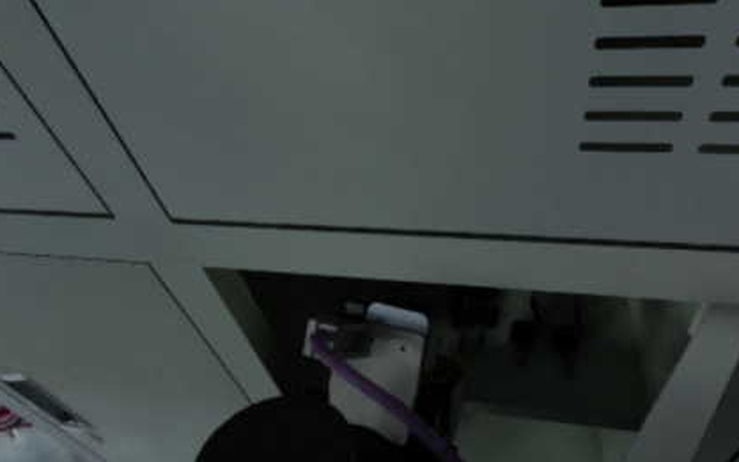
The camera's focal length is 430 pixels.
Question: How far away does the locker key at (465, 317) sit from the point where this was shot?
Answer: Around 424 mm

Question: Please compute the straight-line distance between the point at (293, 324) and the locker key at (465, 317).
Answer: Around 169 mm

Question: Which of the point at (41, 443) and the point at (7, 303) is at the front, depth-wise?
Answer: The point at (7, 303)

Question: Which is at less depth: the point at (645, 439) or the point at (293, 324)?
Answer: The point at (645, 439)

Question: How far does the camera sit from the point at (254, 105)?
Answer: Around 159 mm

Question: Quick one: depth of the point at (385, 186)?
Answer: Around 167 mm

Question: From this vantage point, how far off is the point at (679, 225)?
Answer: Around 138 mm

